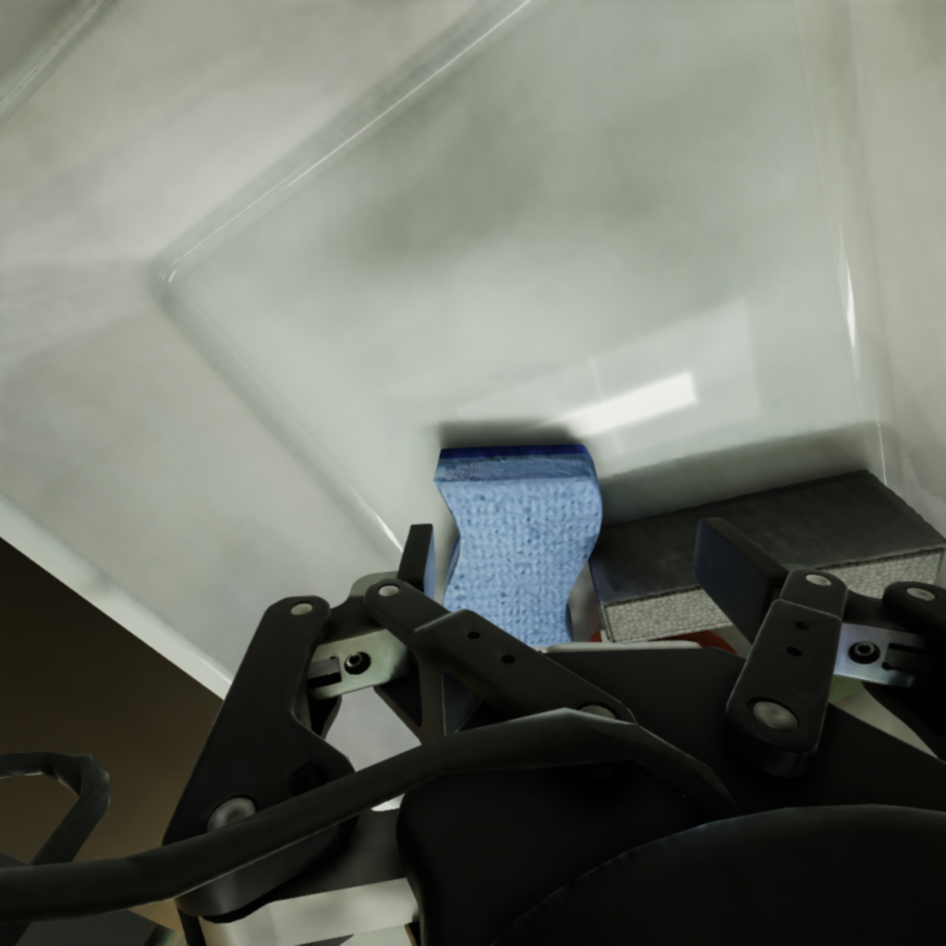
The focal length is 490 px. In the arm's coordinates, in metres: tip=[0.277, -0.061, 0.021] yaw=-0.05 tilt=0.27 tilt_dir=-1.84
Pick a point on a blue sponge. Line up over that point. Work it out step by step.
Blue sponge: pixel (552, 529)
Where the gripper would land: (550, 485)
Offset right in the image ~ 0.003 m
Offset up in the image ~ -0.025 m
Image right, in the arm's axes = (cos(yaw), sin(yaw)) = (cos(-0.05), sin(-0.05)) = (0.999, -0.050)
Image up, in the arm's axes = (-sin(yaw), cos(yaw)) = (0.050, 0.999)
Move = offset right * image right + offset up * image up = 0.003 * (0.999, -0.050) + (-0.025) * (0.050, 0.999) = (0.002, -0.025) m
Target = tip + move = (0.277, -0.061) + (0.002, -0.025) = (0.279, -0.086) m
Distance to move = sqrt(0.002**2 + (-0.025)**2) = 0.025 m
Lined up before the move (within 0.02 m)? 0.025 >= 0.02, so no
